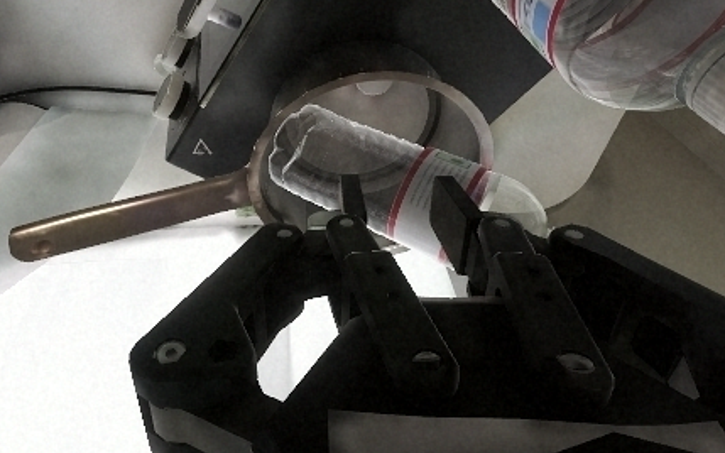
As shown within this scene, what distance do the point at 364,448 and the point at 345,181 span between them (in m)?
0.104

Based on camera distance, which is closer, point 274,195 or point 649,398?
point 649,398

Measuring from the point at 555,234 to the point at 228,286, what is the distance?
92 mm

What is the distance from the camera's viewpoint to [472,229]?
0.141m

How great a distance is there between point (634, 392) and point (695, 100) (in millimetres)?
86

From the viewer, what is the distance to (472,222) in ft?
0.457

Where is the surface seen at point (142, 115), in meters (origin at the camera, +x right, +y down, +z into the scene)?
(-0.290, -0.146, 0.506)

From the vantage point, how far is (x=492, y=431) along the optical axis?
0.071 metres

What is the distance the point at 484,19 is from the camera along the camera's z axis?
283 mm

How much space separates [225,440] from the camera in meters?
0.078

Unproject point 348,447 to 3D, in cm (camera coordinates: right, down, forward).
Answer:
(-0.3, 3.2, 6.7)

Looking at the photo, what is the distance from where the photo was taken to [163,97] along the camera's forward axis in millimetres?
325

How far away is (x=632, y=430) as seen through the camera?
7.4 centimetres

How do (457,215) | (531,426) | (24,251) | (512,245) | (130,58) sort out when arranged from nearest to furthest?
(531,426) < (512,245) < (457,215) < (24,251) < (130,58)

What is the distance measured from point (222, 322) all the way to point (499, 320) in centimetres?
6.0

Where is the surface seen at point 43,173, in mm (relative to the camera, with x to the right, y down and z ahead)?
(-354, -59, 419)

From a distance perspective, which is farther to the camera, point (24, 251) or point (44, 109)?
point (44, 109)

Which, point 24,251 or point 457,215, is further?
point 24,251

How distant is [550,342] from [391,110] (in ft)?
0.862

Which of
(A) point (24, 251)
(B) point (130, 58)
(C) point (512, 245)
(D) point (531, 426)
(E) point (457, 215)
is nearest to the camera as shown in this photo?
(D) point (531, 426)

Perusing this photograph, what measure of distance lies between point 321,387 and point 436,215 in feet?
0.337

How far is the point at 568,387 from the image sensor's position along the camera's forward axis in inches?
3.04

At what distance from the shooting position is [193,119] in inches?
12.00
